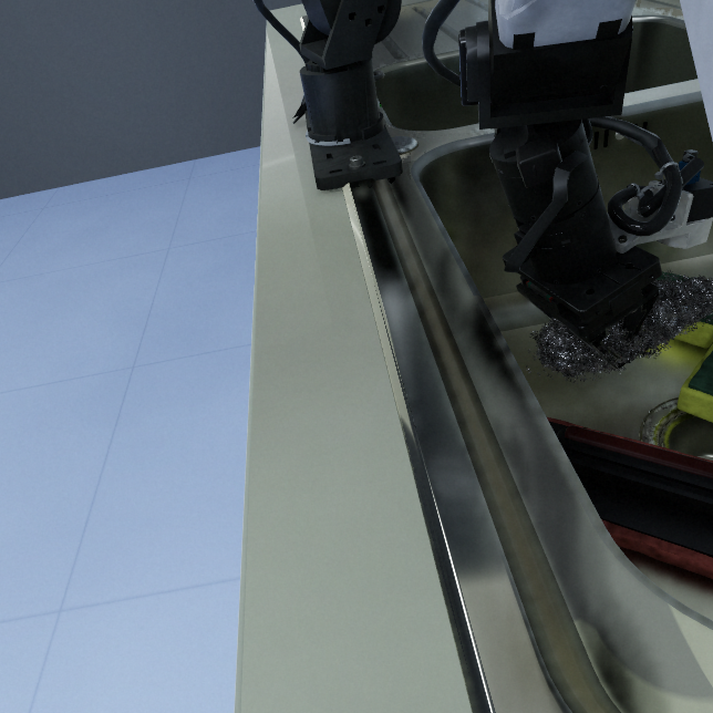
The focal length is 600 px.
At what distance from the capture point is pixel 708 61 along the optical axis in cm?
6.4

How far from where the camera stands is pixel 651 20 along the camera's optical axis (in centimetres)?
77.3

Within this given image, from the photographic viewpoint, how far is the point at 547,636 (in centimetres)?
18.3

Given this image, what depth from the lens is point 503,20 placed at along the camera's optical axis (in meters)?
0.292

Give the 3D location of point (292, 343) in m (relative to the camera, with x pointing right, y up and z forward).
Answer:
(-0.034, 0.007, 0.317)

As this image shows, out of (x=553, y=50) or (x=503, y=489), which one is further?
(x=553, y=50)

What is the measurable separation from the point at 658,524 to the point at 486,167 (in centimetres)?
32.6

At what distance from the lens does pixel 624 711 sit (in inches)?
6.97

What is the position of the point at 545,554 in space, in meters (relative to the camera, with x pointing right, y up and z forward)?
(0.066, -0.069, 0.217)

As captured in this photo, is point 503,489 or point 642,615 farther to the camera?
point 503,489

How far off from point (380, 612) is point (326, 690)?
28 mm

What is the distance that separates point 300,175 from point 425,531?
36.4 centimetres

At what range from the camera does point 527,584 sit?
7.69 inches

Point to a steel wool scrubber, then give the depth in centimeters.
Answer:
[679, 307], 48.6 centimeters

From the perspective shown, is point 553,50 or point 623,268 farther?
point 623,268

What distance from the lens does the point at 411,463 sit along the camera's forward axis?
9.51 inches

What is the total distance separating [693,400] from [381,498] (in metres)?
0.375

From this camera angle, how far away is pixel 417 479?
23.4cm
